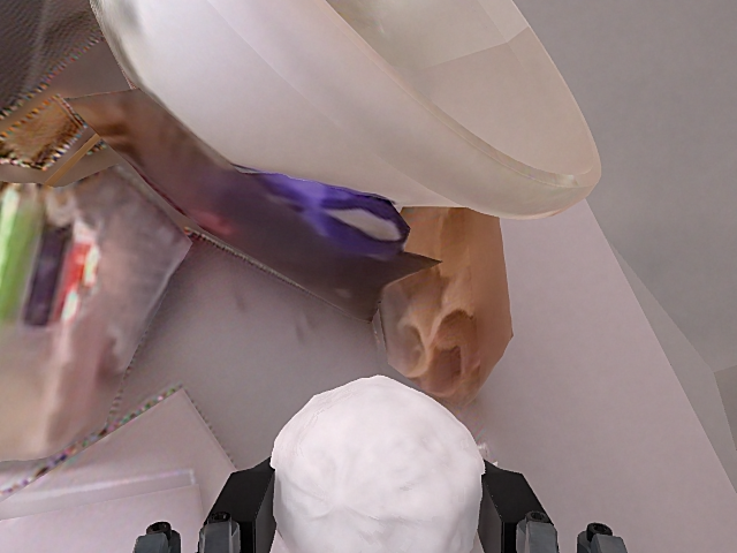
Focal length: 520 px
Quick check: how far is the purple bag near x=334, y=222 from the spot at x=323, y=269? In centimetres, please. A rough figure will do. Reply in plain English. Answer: A straight line from the purple bag near x=334, y=222 to the spot at x=323, y=269 would be 5 cm long.
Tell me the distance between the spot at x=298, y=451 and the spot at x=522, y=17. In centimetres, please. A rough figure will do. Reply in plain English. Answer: Measured in 3D, the distance from the spot at x=298, y=451 to the spot at x=522, y=17 is 42 cm.
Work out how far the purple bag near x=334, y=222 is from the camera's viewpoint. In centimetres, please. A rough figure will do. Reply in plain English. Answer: Relative to the camera, the purple bag near x=334, y=222 sits at a depth of 32 cm.
